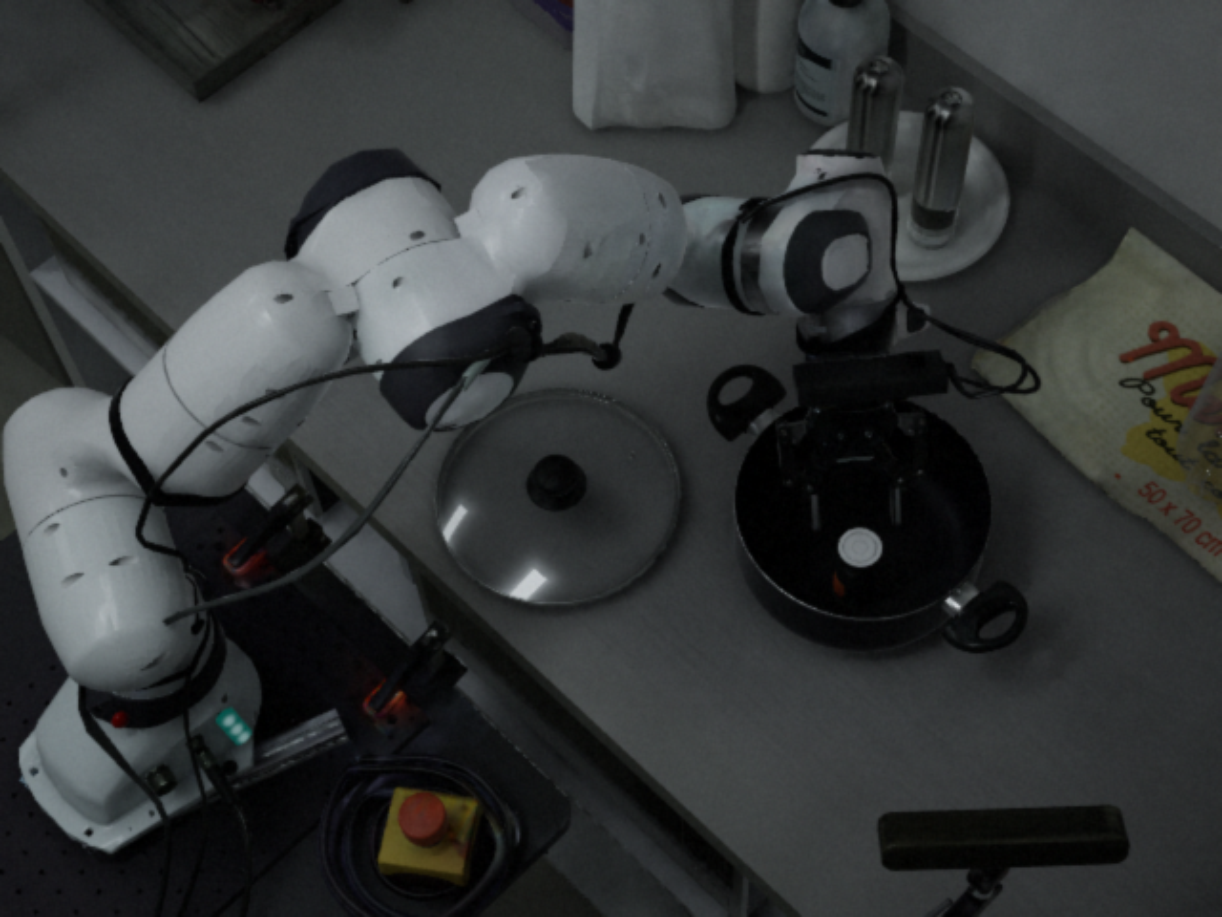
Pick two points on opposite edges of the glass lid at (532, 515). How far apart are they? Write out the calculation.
Physical size ≈ 24.3 cm
Edge pixels: (458, 564), (658, 433)
Size in pixels = √((658 − 458)² + (564 − 433)²) = 239 px
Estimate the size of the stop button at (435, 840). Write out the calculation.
Physical size ≈ 8.2 cm
Edge pixels: (384, 833), (477, 846)
Size in pixels = √((477 − 384)² + (846 − 833)²) = 94 px
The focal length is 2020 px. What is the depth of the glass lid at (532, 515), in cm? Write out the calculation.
Distance from the camera = focal length × physical size / size in pixels = 2020 × 24.3 / 239 = 205.4 cm
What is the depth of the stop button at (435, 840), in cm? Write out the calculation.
Distance from the camera = focal length × physical size / size in pixels = 2020 × 8.2 / 94 = 176.2 cm
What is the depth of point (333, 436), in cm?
207.3
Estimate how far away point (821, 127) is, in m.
2.248
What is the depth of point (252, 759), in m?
1.814
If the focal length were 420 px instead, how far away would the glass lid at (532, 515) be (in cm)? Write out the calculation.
Distance from the camera = focal length × physical size / size in pixels = 420 × 24.3 / 239 = 42.7 cm
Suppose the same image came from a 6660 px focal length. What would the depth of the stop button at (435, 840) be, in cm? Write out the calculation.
Distance from the camera = focal length × physical size / size in pixels = 6660 × 8.2 / 94 = 581.0 cm
